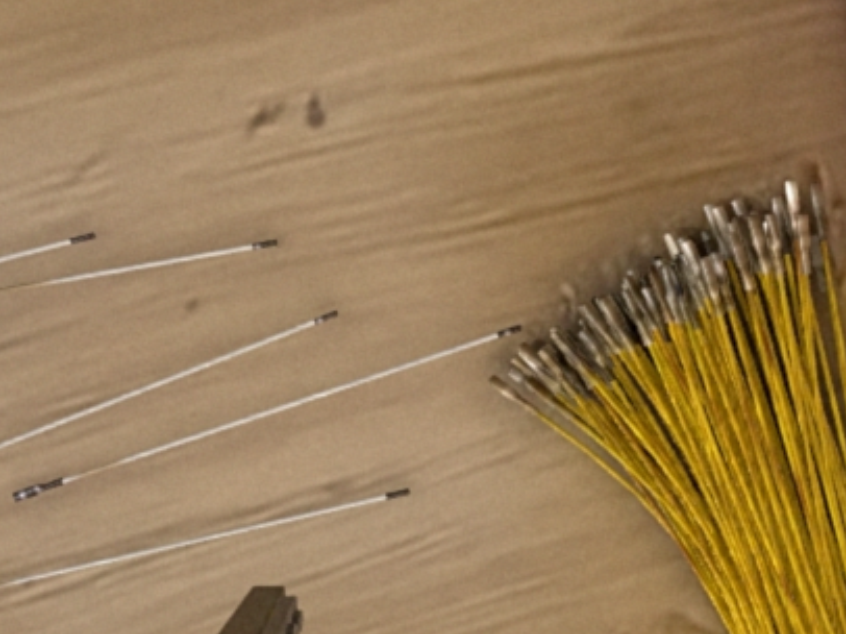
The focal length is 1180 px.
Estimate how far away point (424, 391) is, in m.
0.284
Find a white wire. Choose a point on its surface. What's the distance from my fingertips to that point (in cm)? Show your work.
Where the fingertips would meet: at (576, 618), depth ≈ 18.9 cm
White wire: at (21, 495), depth ≈ 29.2 cm
Forward = object depth - fingertip depth = 29.2 - 18.9 = 10.3 cm
Right of the fingertips ≈ -13.5 cm
Down from the fingertips ≈ -0.6 cm
Total distance = √(forward² + right² + down²) = √(10.3² + (-13.5)² + (-0.6)²) = 17.0 cm
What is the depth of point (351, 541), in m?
0.295
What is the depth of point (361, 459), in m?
0.289
